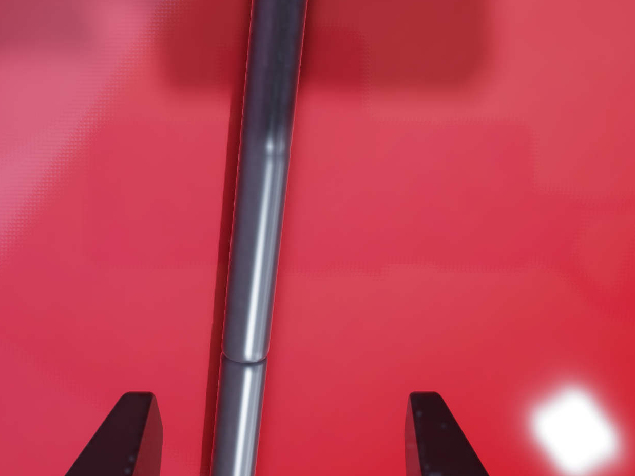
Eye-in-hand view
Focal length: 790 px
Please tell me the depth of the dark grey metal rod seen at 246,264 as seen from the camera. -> About 0.173 meters from the camera.
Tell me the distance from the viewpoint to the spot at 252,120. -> Maybe 0.163 meters.
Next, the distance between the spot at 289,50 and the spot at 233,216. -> Around 0.039 meters.
